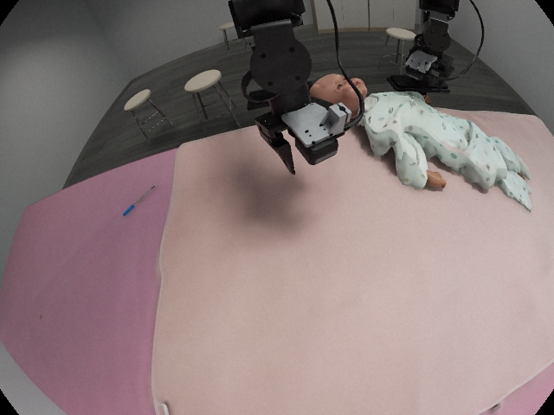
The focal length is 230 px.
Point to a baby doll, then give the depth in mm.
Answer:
(395, 121), 382 mm

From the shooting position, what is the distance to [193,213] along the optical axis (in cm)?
46.6

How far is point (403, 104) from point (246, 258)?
45.1 centimetres

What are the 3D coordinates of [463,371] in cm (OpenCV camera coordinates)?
(29.6, 26.0, 20.7)

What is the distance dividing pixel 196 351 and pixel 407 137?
0.562 meters

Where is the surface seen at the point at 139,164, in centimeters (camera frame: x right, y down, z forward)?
(-42.7, -13.3, 61.4)

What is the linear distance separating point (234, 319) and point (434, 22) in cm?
64.1

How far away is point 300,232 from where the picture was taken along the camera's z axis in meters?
0.396

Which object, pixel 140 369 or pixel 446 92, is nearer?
pixel 140 369

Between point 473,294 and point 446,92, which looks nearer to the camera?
point 473,294

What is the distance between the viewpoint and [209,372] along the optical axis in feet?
0.974

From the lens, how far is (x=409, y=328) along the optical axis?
274 millimetres

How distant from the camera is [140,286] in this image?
1.323 ft

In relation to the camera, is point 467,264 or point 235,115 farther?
point 235,115

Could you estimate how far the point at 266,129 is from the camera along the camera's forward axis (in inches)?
11.22

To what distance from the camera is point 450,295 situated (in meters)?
0.278

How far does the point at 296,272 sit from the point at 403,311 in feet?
0.613

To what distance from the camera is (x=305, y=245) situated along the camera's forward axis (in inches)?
15.02
